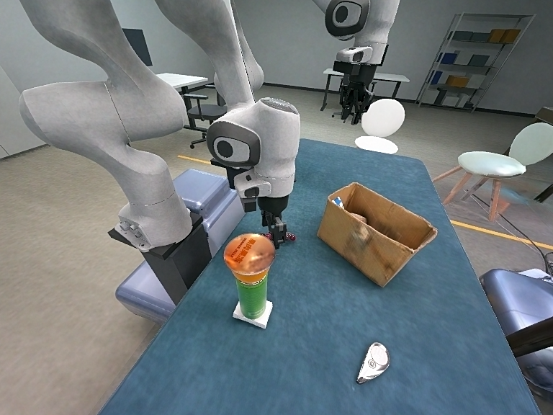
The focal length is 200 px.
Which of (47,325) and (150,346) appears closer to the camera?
(150,346)

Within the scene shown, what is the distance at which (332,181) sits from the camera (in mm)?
891

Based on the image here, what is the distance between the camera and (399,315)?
0.465 m

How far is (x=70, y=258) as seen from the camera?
4.522ft

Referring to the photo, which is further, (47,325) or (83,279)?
(83,279)

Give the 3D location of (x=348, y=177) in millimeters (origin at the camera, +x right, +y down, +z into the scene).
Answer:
(336, -139, 922)

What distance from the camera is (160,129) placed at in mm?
411

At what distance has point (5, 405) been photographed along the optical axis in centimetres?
83.9

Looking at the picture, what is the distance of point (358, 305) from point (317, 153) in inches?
32.45

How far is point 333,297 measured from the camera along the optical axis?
0.490 m

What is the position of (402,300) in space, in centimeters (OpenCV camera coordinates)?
(31.4, 23.0, 49.3)

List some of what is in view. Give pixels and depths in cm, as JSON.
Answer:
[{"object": "teardrop shaped correction tape", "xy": [375, 359], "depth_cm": 38.7}, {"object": "white box", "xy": [237, 313], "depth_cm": 42.9}, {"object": "cardboard box", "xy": [384, 239], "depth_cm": 45.0}]

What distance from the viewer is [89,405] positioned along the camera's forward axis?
0.850 m

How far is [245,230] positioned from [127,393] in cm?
41.9

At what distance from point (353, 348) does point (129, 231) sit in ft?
2.149

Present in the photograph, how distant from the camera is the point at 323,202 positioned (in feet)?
2.528

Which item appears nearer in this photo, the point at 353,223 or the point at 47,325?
the point at 353,223

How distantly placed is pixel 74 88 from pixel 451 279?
0.928 metres
